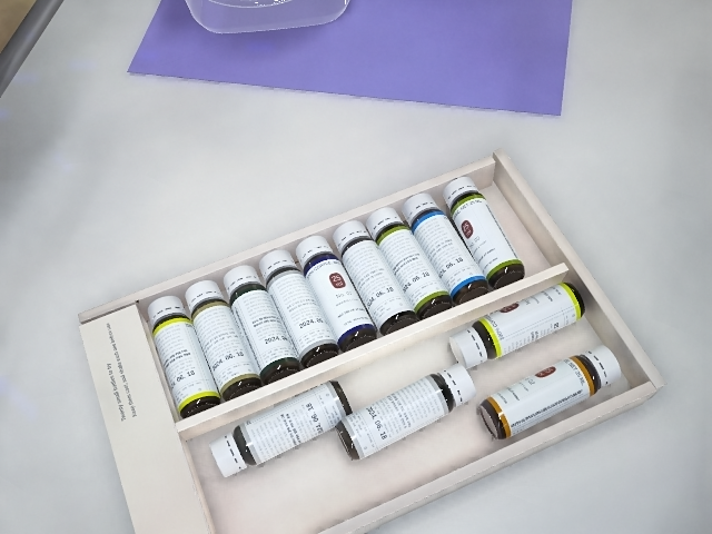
The spot at (486, 295) is how far from the camera?
a: 470.2 centimeters
b: 47.1 centimeters
c: 101.4 centimeters
d: 218.4 centimeters
-> b
How far away from the viewer does the small white bottle at (513, 419) sit?
a: 136.1 centimeters
b: 76.6 centimeters
c: 43.1 centimeters
d: 24.3 centimeters
-> c
In this image, is the spot at (414, 49) over 40 centimeters away from the camera?
a: Yes
b: No
-> a
